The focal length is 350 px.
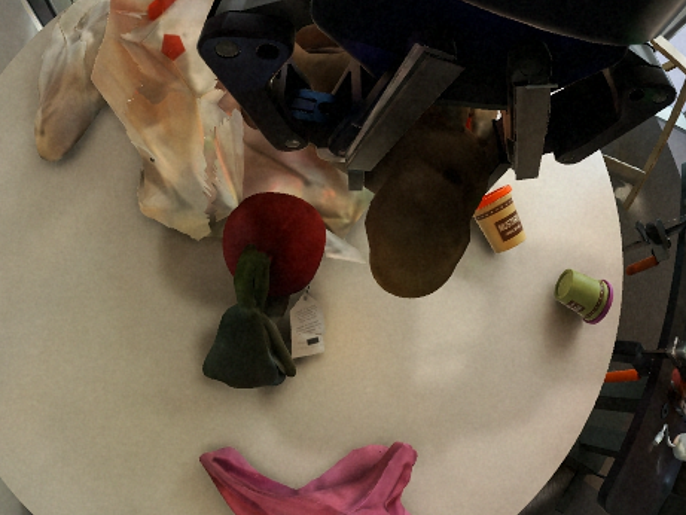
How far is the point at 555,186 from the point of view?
1.221ft

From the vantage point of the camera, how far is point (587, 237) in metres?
0.362

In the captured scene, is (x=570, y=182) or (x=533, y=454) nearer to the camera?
(x=533, y=454)

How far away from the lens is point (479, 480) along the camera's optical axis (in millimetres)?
274

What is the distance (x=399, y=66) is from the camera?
0.072 metres

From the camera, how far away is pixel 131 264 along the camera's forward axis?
0.280m

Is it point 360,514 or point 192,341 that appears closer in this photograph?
point 360,514

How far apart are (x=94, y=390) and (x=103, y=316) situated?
0.071 metres

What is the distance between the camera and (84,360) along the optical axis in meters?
0.251

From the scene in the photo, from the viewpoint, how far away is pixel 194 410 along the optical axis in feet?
0.849

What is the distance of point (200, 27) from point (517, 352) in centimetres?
40.4

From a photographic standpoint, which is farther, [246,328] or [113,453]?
[113,453]

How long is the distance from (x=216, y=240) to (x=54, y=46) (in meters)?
0.378

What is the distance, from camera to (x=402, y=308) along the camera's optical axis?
0.306m

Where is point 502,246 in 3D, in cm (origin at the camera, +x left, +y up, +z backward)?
(-15.3, 1.1, -30.7)

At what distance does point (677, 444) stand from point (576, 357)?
211 millimetres

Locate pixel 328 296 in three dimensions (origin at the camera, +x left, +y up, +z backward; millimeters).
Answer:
(13, -34, -300)
